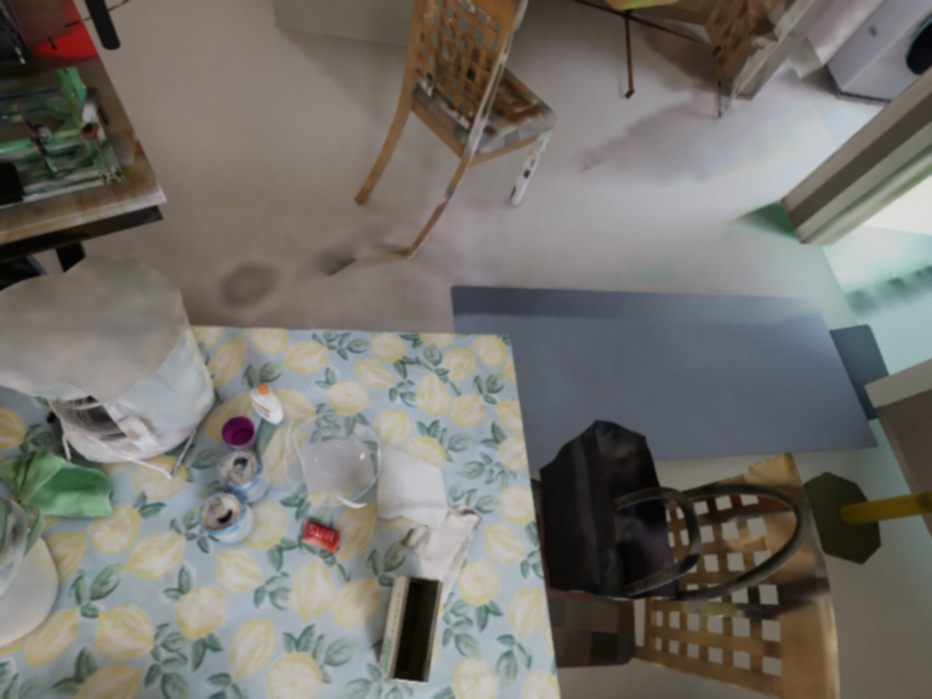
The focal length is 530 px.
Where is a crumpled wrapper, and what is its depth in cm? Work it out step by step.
Pixel: (433, 544)
Edge pixels: (404, 532), (464, 558)
Apparent span = sqrt((464 - 404)**2 + (558 - 532)**2) = 65 px
Real span ~ 11.8 cm
Distance from the camera = focal length * real span / apparent span = 530 * 11.8 / 65 = 96.2 cm
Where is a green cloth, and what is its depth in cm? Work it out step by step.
Pixel: (63, 489)
Edge pixels: (9, 458), (109, 515)
Apparent span = sqrt((109 - 9)**2 + (515 - 458)**2) = 115 px
Real span ~ 18.0 cm
Distance from the camera = focal length * real span / apparent span = 530 * 18.0 / 115 = 83.0 cm
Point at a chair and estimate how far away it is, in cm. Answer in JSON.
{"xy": [476, 123], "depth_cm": 168.3}
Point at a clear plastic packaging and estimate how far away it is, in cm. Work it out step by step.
Pixel: (324, 476)
Edge pixels: (283, 455), (381, 462)
Apparent span = sqrt((381 - 283)**2 + (462 - 455)**2) = 98 px
Real span ~ 17.2 cm
Distance from the camera = focal length * real span / apparent span = 530 * 17.2 / 98 = 93.0 cm
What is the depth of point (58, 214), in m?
0.972
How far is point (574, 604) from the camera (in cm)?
126.9
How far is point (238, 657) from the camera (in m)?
0.808
